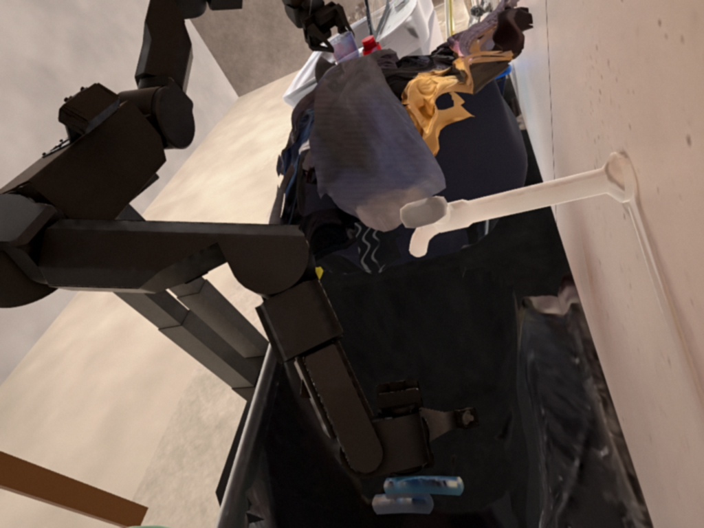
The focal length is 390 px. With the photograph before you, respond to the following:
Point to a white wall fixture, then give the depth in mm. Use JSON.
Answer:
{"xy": [559, 192], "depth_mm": 264}

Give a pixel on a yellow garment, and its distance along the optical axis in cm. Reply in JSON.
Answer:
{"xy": [428, 86], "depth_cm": 58.4}

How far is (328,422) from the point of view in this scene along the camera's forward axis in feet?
1.48

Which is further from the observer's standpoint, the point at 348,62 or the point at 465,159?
the point at 348,62

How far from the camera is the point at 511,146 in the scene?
0.60 meters

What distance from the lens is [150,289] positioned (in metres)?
0.52

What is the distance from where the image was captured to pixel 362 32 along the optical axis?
167.0 cm

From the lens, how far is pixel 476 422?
0.55 metres

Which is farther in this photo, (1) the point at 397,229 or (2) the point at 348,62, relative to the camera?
(2) the point at 348,62

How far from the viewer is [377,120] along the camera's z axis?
580mm

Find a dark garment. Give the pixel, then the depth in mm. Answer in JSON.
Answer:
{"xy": [361, 183], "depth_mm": 574}

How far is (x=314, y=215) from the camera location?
2.325 ft

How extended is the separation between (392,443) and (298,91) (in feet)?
4.19

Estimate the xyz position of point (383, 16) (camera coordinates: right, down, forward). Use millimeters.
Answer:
(119, -940, 1472)

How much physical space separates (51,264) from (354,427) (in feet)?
1.39

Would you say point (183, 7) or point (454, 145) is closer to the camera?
point (454, 145)

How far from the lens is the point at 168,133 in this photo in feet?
2.51

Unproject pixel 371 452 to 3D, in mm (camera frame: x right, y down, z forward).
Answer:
(22, 213, 441)

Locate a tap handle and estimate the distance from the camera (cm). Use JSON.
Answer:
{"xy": [426, 214], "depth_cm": 26.0}
